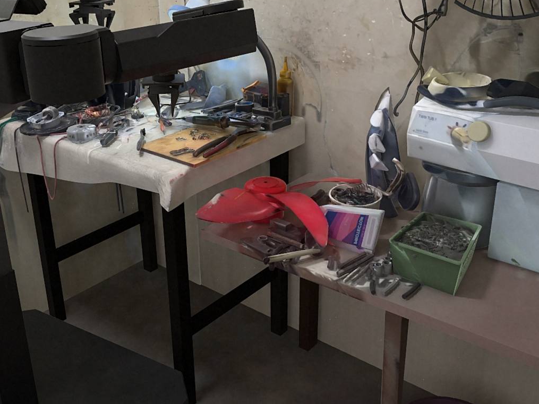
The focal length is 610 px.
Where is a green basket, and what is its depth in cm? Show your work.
Pixel: (420, 272)
Endpoints: (393, 235), (470, 261)
Apparent size = sqrt((470 - 393)^2 + (261 - 235)^2) = 81 px
Real size ≈ 14.6 cm
Distance = focal length * real size / apparent size = 610 * 14.6 / 81 = 110.0 cm
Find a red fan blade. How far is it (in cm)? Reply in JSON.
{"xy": [241, 203], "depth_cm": 134.4}
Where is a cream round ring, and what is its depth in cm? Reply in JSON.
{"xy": [475, 91], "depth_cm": 113.5}
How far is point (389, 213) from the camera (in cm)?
138.6
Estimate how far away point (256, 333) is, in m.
1.88
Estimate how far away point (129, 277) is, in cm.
221.8
